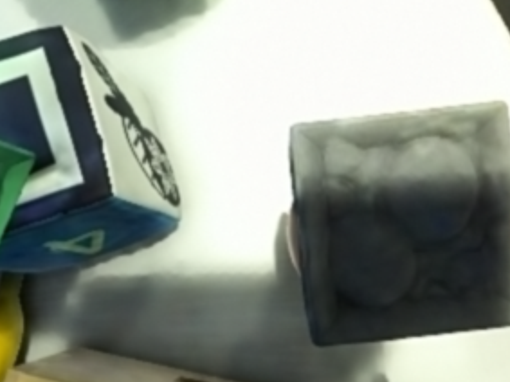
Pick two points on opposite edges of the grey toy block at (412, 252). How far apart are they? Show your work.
Real size ≈ 5.3 cm
Edges: (397, 112), (422, 336)
Size in pixels = √((422 - 397)² + (336 - 112)²) = 225 px
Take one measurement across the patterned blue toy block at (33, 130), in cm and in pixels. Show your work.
Real size ≈ 10.3 cm
Edges: (3, 39), (77, 262)
Size in pixels = √((77 - 3)² + (262 - 39)²) = 235 px
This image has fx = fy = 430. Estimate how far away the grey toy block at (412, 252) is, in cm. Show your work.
Distance from the camera = focal length · real size / size in pixels = 430 · 5.3 / 225 = 10.1 cm
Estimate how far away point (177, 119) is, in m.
0.242
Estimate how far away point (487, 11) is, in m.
0.236
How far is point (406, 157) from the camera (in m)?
0.103
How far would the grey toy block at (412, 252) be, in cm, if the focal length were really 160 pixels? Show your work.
Distance from the camera = focal length · real size / size in pixels = 160 · 5.3 / 225 = 3.8 cm
